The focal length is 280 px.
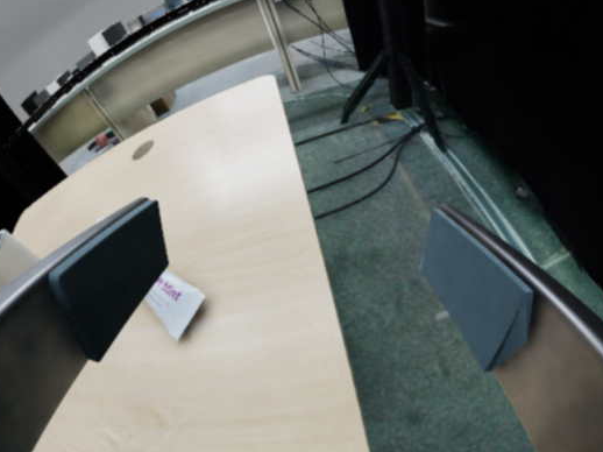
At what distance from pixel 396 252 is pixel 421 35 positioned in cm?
113.8

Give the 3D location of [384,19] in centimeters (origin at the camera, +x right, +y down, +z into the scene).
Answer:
(32.3, -79.2, 85.0)

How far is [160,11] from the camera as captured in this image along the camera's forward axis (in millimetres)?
1066

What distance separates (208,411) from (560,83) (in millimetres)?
1214

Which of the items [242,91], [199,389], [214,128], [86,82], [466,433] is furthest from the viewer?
[86,82]

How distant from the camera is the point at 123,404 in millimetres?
180

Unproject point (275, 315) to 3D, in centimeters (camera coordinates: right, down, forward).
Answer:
(-1.9, 6.5, 20.0)

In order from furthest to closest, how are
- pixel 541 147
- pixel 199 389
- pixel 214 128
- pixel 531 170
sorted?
pixel 531 170
pixel 541 147
pixel 214 128
pixel 199 389

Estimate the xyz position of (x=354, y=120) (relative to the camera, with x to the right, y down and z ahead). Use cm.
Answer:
(24.2, -47.9, 121.1)

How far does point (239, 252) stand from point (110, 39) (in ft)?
5.660

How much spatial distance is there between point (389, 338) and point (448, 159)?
695 millimetres

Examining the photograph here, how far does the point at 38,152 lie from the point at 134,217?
5.701 feet

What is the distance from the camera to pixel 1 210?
971 mm

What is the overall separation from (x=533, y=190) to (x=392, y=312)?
2.279 feet

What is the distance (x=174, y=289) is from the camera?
213mm

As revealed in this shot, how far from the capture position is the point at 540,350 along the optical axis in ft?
0.104

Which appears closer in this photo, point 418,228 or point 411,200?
point 418,228

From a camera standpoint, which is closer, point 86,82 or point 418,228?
point 418,228

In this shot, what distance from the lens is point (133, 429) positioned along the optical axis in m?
0.166

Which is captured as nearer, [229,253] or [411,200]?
[229,253]

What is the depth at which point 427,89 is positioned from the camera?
1.254 m

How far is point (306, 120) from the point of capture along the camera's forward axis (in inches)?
52.57

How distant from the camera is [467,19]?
0.851 meters
